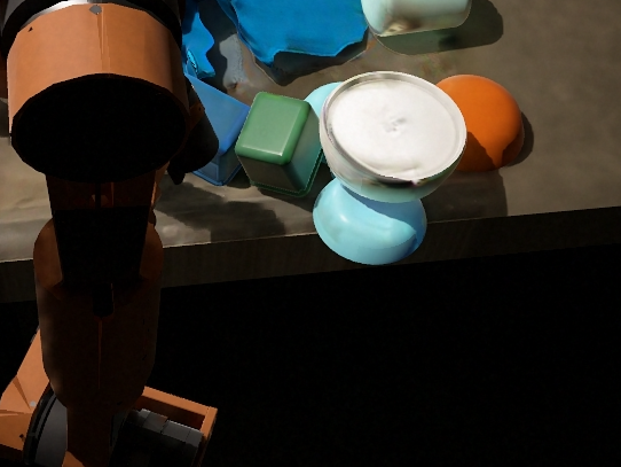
**Question:** What is the distance between the camera and the white upturned bowl at (391, 125) in m? Return JSON.
**Answer:** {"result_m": 1.057}

**Question:** What is the depth value of the green plastic box at (276, 132) in m? Return JSON.
**Answer:** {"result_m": 1.046}

**Question:** So how far is the white upturned bowl at (391, 125) from the green plastic box at (276, 132) in m? Return JSON.
**Answer:** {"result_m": 0.109}

**Question:** Estimate the camera's range to the surface at (558, 186). [m] Return JSON.
**Answer:** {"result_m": 1.137}

**Question:** Could you estimate how far the surface at (565, 418) is from the camera in m? Return JSON.
**Answer:** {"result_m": 2.040}

**Question:** Judge whether the surface at (235, 441) lies more than 1 m away from the camera. Return JSON.
**Answer:** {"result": true}

**Question:** Now find how far the surface at (235, 441) is from the surface at (534, 253). [m] Return JSON.
**Answer:** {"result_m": 0.714}

**Question:** Is it the surface at (534, 253) or the surface at (268, 161) that's farther from the camera? Return JSON.
**Answer:** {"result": "surface at (534, 253)"}

